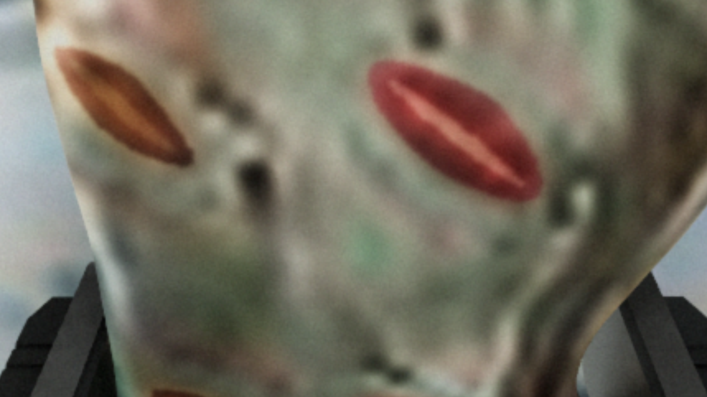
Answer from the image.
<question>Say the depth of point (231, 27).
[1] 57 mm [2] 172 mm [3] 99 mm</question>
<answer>3</answer>
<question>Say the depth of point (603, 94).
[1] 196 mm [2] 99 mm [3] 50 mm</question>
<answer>2</answer>
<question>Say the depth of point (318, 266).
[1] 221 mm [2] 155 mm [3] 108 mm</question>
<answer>3</answer>
